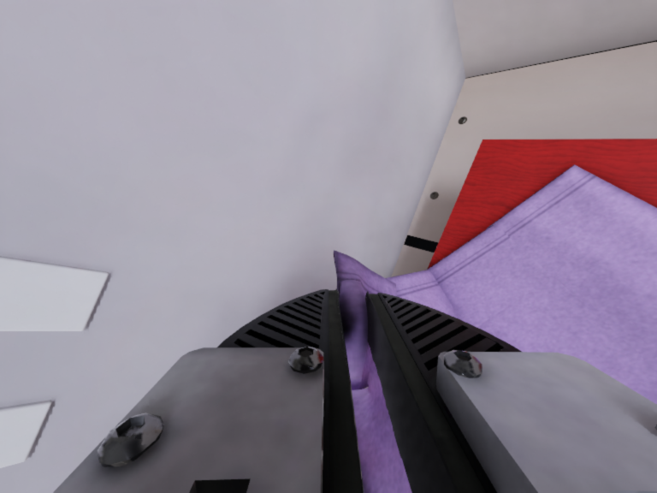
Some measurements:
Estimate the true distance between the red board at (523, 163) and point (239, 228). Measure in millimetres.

283

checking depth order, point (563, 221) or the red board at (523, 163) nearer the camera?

point (563, 221)

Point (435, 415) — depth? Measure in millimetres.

45

